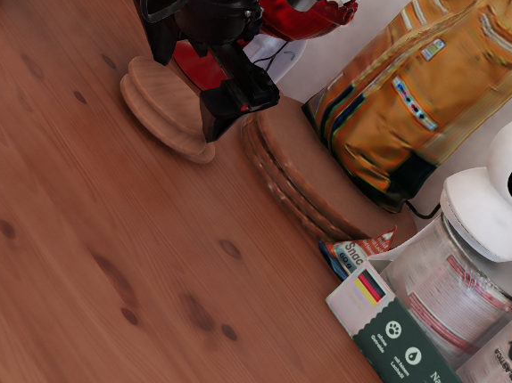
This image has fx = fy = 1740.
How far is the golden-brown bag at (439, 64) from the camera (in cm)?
157.5
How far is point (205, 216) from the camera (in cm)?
134.9
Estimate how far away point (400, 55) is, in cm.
153.1
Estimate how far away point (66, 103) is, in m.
1.32
